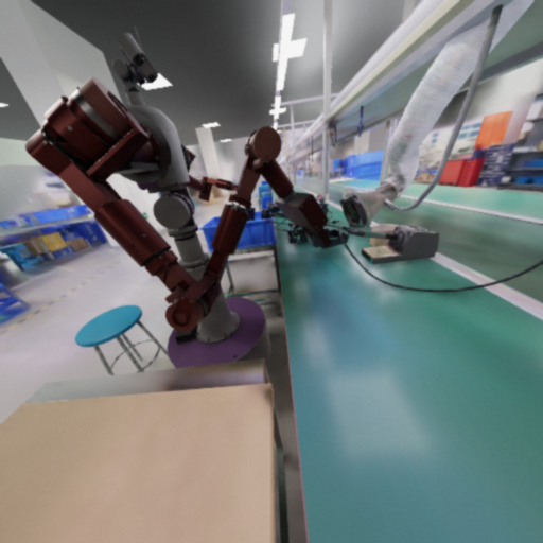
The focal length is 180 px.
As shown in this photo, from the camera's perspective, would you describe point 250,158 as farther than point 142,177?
No

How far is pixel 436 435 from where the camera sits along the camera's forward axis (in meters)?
0.186

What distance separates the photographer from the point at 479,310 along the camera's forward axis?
12.47 inches

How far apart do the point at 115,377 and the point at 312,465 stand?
21.69 inches

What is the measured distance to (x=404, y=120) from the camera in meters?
0.500

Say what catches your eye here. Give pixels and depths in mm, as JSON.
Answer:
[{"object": "black soldering iron stand", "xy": [424, 243], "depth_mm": 468}, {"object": "flexible tube", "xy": [468, 46], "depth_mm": 371}]

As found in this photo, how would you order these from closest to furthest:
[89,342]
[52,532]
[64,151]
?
[52,532] → [64,151] → [89,342]

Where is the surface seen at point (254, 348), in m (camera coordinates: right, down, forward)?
(-0.088, 0.387, 0.926)

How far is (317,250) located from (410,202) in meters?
0.844

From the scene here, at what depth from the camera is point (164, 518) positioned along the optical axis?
0.817 ft

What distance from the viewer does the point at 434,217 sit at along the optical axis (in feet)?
2.511

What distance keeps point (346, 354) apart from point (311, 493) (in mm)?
154

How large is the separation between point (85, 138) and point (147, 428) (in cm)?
53.2

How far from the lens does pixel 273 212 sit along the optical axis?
48.07 inches

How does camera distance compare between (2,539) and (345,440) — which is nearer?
(345,440)

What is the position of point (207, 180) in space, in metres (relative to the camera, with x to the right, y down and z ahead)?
(-0.465, -0.657, 1.333)

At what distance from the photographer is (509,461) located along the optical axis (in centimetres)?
16.5

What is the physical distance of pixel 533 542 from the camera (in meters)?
0.131
